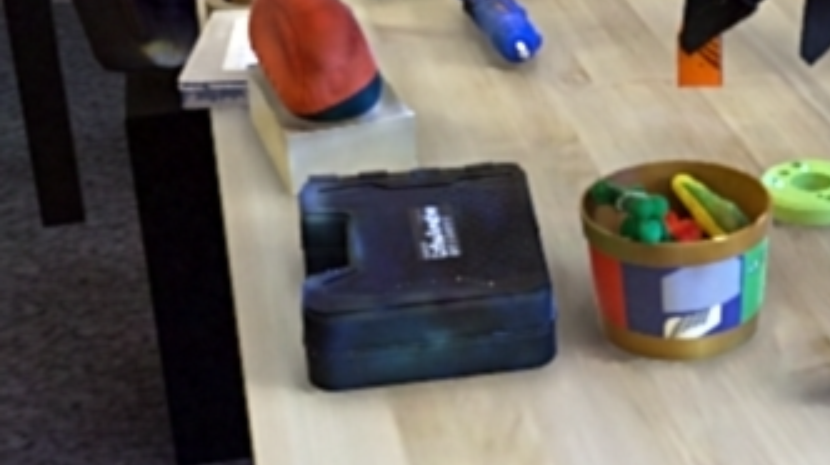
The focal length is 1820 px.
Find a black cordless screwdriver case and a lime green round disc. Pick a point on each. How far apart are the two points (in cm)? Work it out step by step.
Black cordless screwdriver case: at (463, 243), depth ≈ 132.7 cm
Lime green round disc: at (793, 198), depth ≈ 147.3 cm
Difference in the image plane ≈ 25.4 cm
Depth difference = 147.3 - 132.7 = 14.6 cm
Distance = √(difference in the image plane² + depth difference²) = √(25.4² + 14.6²) = 29.3 cm
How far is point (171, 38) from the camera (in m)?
2.381
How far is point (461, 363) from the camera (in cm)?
126.2
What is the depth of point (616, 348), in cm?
130.2
